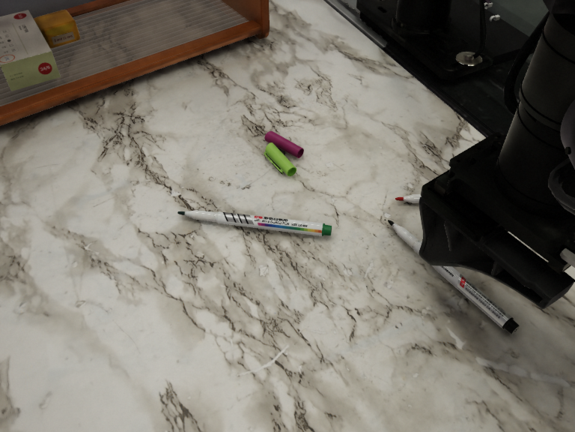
Is the white pen at (487,305) farther from the camera than the magenta pen cap at (291,148)? Reply YES or NO. -> NO
What's farther from the viewpoint: the spot at pixel (105,301) or the small box at (37,61)? -> small box at (37,61)
I'd like the distance from the camera to the spot at pixel (129,273). Give it in centimeters. Round it. Just the number. -> 46
How far are the small box at (37,61) and the white pen at (487,305) from each other in centimeters? Round it. Just the number. -> 51
Estimate the camera's range to the spot at pixel (233,169). Give it in centimeters. Round it. Just the number. -> 54
Compared with the spot at pixel (457,262), is the spot at pixel (494,72) farther from the camera? Reply YES or NO. -> YES
